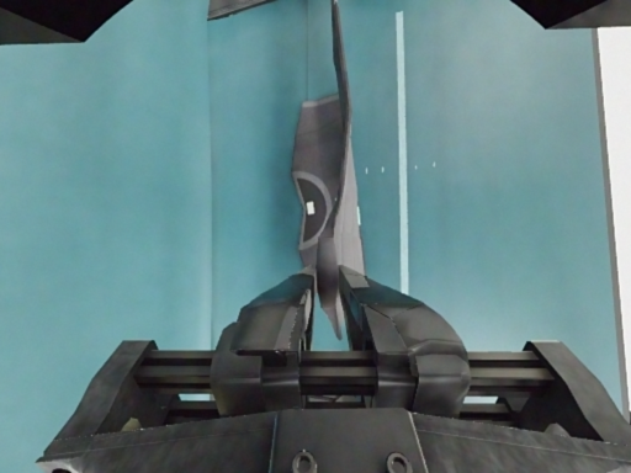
From the lens, pixel 77,64 is about 0.380 m away.
In camera coordinates, pixel 535,190 has a depth of 0.428 m.
Pixel 42,159 is at a depth of 0.340 m.
Pixel 185,343 and pixel 433,292 are 0.491 m apart.
From the lens, pixel 433,292 is about 0.463 m away.
The z-distance from the camera to pixel 222,133 is 0.625 m.
